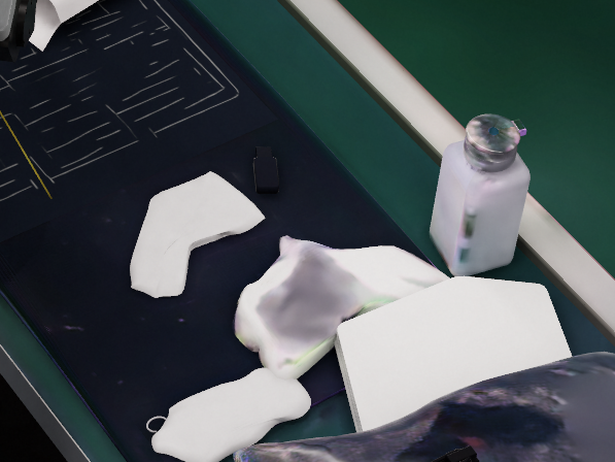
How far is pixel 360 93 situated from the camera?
1.981 meters

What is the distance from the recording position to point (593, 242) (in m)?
1.895

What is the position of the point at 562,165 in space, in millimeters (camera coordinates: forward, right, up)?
(1949, 205, 52)

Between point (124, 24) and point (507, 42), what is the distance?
12.66 inches

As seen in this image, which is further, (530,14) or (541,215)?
(530,14)

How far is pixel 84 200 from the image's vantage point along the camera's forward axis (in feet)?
6.141

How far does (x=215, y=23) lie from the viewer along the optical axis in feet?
6.638

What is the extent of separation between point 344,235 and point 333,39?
21.1cm

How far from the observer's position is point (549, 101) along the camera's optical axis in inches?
78.63

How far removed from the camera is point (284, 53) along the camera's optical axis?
2.006 m

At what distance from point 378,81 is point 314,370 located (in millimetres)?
304

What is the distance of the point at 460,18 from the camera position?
6.748 feet

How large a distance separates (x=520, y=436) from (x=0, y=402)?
115.3cm

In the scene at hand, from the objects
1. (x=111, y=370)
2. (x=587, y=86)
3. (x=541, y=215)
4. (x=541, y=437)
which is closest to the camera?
(x=541, y=437)

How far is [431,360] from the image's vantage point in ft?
5.802

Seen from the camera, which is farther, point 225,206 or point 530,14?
point 530,14

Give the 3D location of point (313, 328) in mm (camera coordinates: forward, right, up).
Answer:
(1782, 5, -71)
